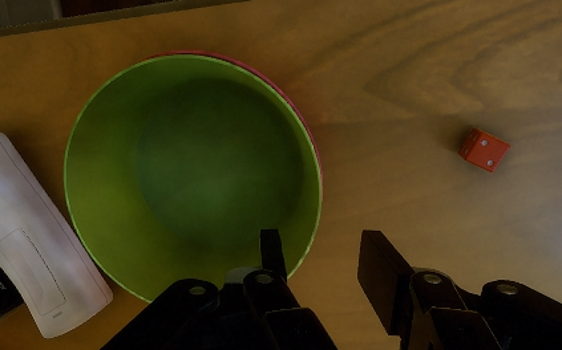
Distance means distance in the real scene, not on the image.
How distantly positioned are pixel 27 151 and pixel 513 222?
0.283m

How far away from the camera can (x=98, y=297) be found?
0.258 meters

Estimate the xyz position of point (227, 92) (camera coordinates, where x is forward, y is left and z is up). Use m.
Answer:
(0.227, 0.028, 0.042)

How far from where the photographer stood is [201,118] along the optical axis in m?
0.232

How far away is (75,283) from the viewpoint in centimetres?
25.2

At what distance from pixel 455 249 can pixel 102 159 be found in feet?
0.633

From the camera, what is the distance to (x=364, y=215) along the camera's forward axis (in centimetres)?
24.8

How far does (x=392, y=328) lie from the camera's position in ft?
0.455

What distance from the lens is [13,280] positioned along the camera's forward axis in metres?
0.259

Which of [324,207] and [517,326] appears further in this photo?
[324,207]

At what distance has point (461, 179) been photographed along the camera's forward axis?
0.774 feet

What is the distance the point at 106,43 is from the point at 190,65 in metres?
0.075

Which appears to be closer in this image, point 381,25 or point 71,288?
point 381,25

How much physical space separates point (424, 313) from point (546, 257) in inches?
6.53

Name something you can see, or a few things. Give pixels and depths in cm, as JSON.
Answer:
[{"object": "red die", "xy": [492, 151], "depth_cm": 21.5}]

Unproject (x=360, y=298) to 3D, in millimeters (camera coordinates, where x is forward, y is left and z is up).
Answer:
(262, -46, -73)

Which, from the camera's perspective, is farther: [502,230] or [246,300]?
[502,230]

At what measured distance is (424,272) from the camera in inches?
5.17
